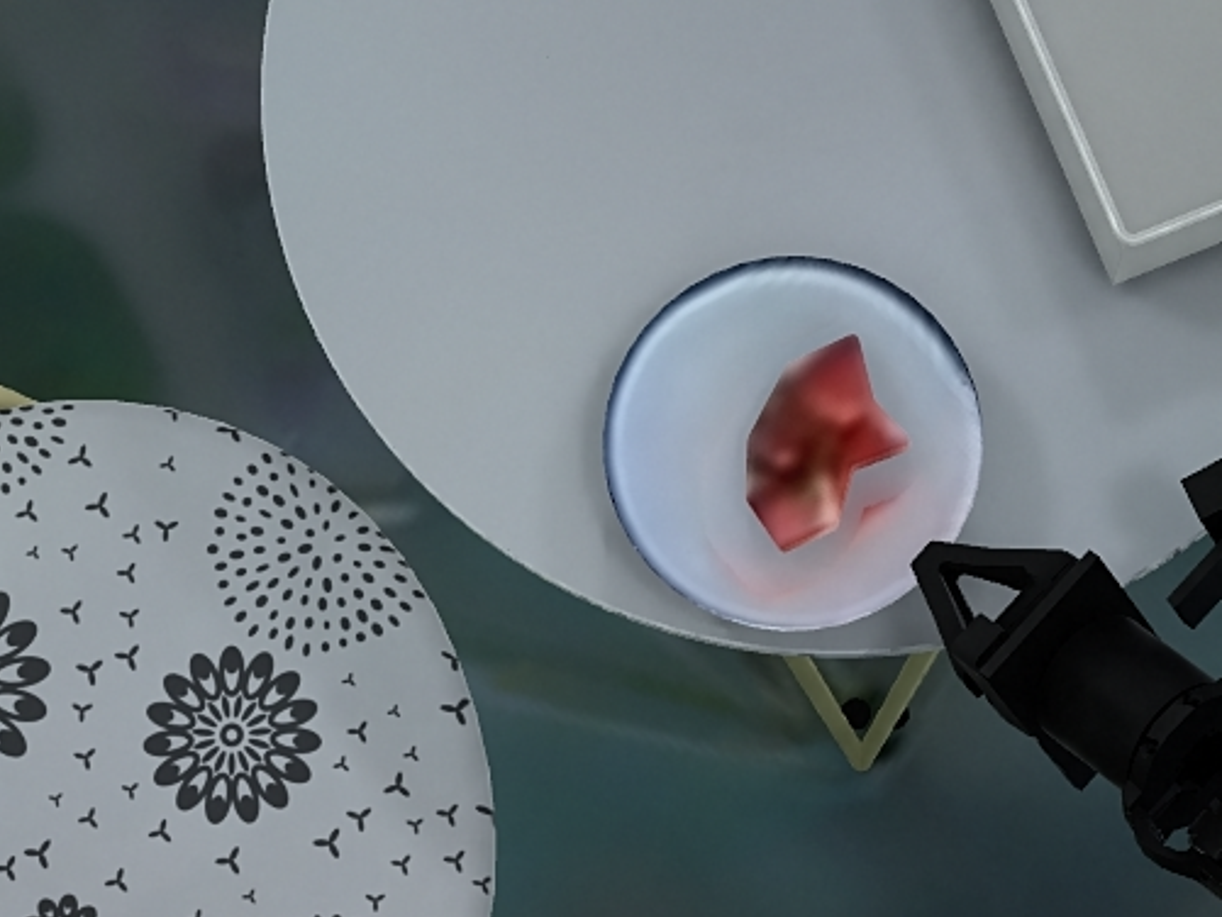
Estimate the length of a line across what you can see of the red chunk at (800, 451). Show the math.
Physical span ≈ 6.4 cm
Edge pixels: (746, 480), (883, 409)
Span in the image = √((883 − 746)² + (480 − 409)²) = 154 px
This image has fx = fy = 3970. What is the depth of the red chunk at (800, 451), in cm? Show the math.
Depth = focal length × physical span / span in the image = 3970 × 6.4 / 154 = 165.0 cm
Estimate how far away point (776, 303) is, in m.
1.691
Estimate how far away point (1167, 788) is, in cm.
154.0
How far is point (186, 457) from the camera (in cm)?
193.0
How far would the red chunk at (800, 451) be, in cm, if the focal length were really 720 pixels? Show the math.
Depth = focal length × physical span / span in the image = 720 × 6.4 / 154 = 29.9 cm
